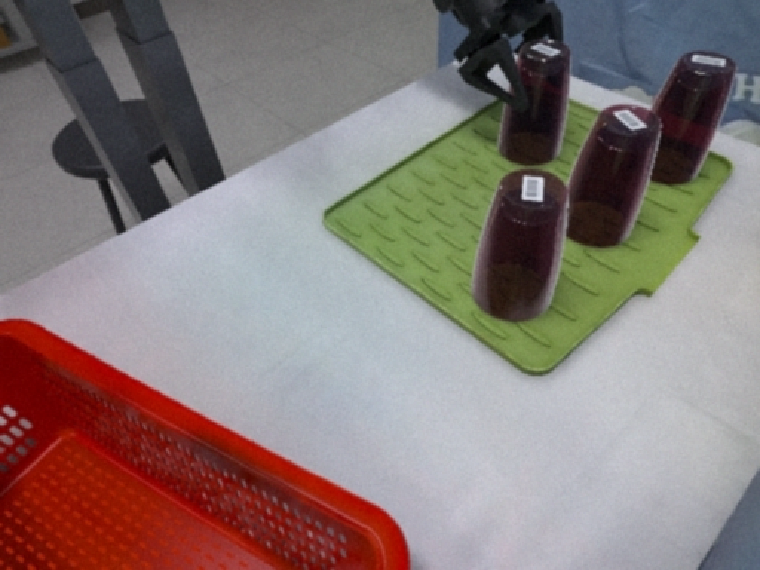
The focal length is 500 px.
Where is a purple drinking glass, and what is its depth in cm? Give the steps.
Pixel: (682, 115)
Endpoints: (653, 104), (716, 129)
Size in pixels = √((716 - 653)² + (129 - 104)²) = 68 px
Physical size ≈ 6.9 cm
Depth = focal length · physical size / size in pixels = 500 · 6.9 / 68 = 50.7 cm
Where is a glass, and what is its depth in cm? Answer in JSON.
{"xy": [539, 69], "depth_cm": 53.0}
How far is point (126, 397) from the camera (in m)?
0.31
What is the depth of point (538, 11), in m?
0.55
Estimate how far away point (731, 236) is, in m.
0.52
